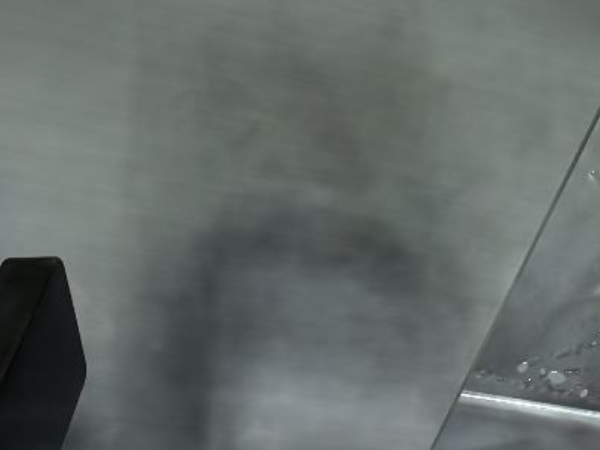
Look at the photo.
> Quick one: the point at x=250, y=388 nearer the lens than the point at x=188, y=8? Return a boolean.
false
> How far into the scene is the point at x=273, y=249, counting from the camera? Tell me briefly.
Roughly 52.0 centimetres from the viewpoint.
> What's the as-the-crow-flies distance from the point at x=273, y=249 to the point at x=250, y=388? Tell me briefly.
11.1 centimetres
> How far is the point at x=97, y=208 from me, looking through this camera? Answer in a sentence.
It's 50.1 centimetres away.
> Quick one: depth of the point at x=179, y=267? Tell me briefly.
Roughly 52.6 centimetres.
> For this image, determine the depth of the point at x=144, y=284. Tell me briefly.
Somewhere near 53.3 centimetres.
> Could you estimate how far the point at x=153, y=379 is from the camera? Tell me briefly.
57.9 centimetres, roughly.
